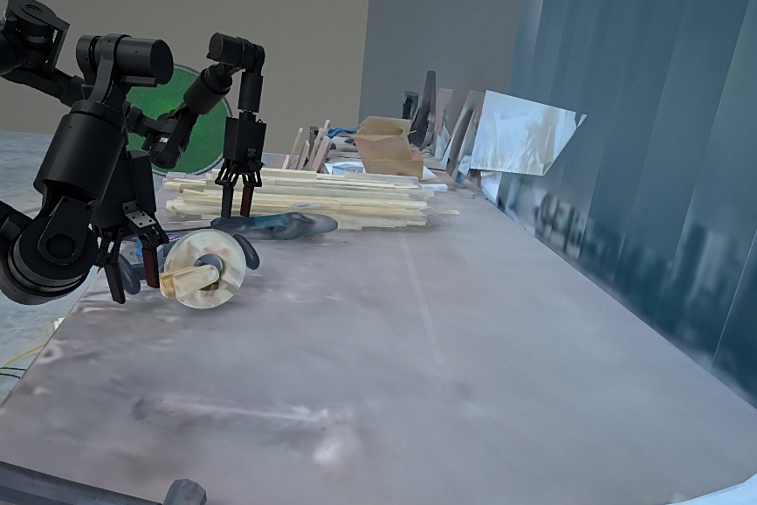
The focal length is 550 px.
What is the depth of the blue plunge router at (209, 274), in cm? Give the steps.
Physical span: about 16.0 cm
Opposite edges: (206, 228), (212, 307)
Span in the image = sqrt((212 - 206)^2 + (307 - 228)^2) = 79 px
Distance from the camera = focal length * physical span / span in the image = 550 * 16.0 / 79 = 111.4 cm
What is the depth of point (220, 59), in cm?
117.1
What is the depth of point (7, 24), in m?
1.094
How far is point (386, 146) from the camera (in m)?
2.300
